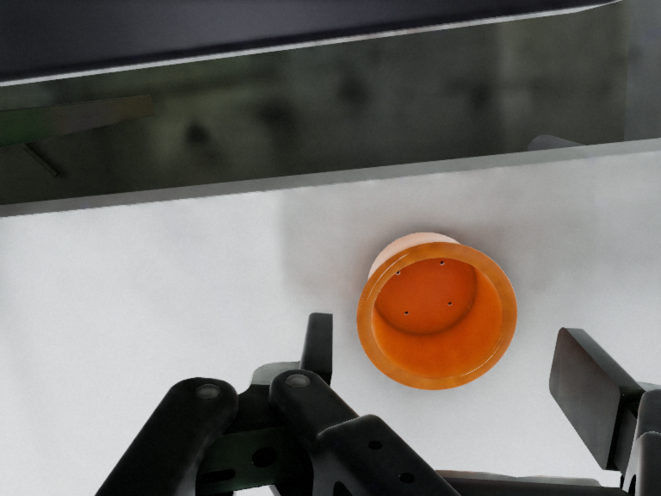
**Across and up/down, how far is the orange cup at <421, 351> from where the TCP is pointing in cm?**
Approximately 0 cm left and 2 cm down.

**How far the fingers are from point <60, 350> in cm?**
My estimate: 15 cm.

**In this camera frame, is point <69, 451> above or below where the gripper is pointing, i.e. should it move up or down?**
Camera frame says down.

**Point <73, 318> sideways from the fingers: how far in cm?**
Best guess: 13 cm left.

**Point <69, 451>: how far in front of the fingers, along the direction the hand points in cm?**
That'd be 4 cm.

